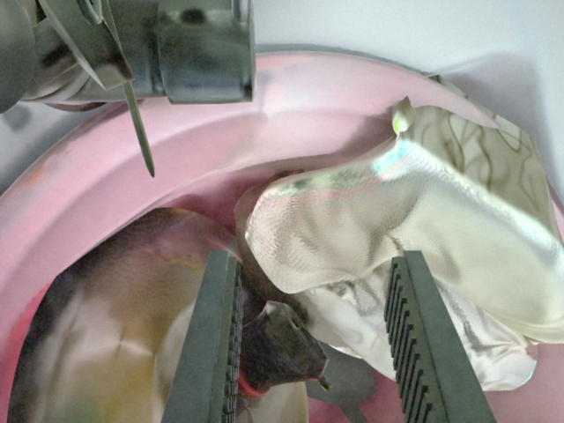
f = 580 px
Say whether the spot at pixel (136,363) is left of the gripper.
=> Yes.
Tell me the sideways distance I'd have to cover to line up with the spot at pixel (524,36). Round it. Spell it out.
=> Right eleven centimetres.
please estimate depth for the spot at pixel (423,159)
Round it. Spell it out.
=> Twenty-five centimetres.
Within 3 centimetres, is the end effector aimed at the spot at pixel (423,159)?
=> No.
